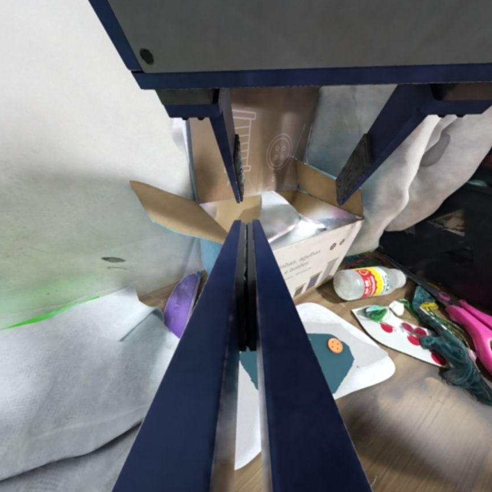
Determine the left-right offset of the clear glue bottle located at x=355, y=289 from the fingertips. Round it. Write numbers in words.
Right: twelve centimetres
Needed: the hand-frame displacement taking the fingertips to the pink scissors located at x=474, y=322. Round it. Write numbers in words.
Right: twenty-five centimetres, then down: twelve centimetres, then forward: six centimetres
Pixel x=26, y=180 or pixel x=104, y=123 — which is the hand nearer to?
Pixel x=104, y=123
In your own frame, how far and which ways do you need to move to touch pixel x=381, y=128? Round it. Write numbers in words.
Right: eight centimetres, then up: six centimetres, then forward: five centimetres
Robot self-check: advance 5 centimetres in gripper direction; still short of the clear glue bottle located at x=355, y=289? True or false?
True
